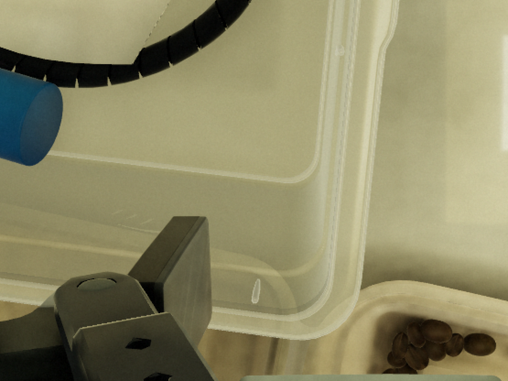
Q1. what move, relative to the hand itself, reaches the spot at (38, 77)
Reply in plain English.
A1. My fingers reach the spot at (38, 77) once I move 12.1 cm to the left, 1.6 cm up and 14.9 cm forward.

